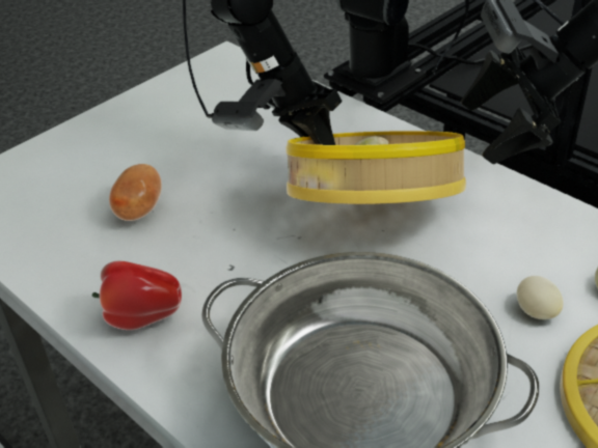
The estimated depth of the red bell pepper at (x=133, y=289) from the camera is 87.6 cm.
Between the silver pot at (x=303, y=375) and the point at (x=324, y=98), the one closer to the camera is the silver pot at (x=303, y=375).
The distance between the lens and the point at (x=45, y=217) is 108.5 cm.
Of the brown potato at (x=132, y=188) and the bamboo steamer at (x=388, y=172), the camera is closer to the bamboo steamer.
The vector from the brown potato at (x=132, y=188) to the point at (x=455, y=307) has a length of 43.7 cm.
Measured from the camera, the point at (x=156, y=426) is 83.7 cm away.
